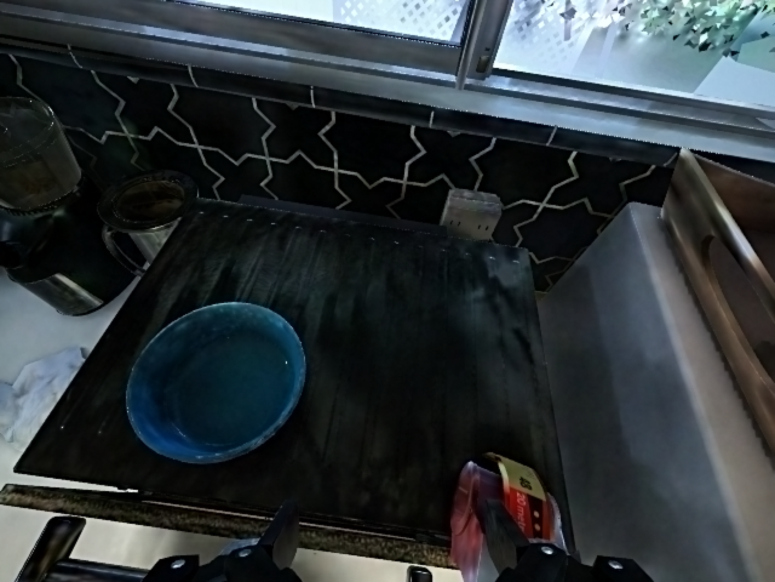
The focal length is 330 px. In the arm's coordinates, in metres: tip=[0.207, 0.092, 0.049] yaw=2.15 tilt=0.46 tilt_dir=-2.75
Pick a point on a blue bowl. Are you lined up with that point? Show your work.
Blue bowl: pixel (178, 406)
Where the gripper would land: (379, 510)
Offset right in the image ≈ -0.155 m
Offset up in the image ≈ 0.066 m
Image right, in the arm's axes = (cos(yaw), sin(yaw)) = (cos(2.15), sin(2.15)) = (-0.547, 0.837)
Image up, in the arm's axes = (-sin(yaw), cos(yaw)) = (-0.837, -0.547)
Move = offset right × image right + offset up × image up = -0.155 × (-0.547, 0.837) + 0.066 × (-0.837, -0.547) = (0.030, -0.166) m
Target = tip + move = (0.207, 0.092) + (0.030, -0.166) = (0.237, -0.074) m
Distance to move = √(0.030² + (-0.166)²) = 0.169 m
Lined up (within 0.02 m)? 0.169 ≥ 0.02, so no
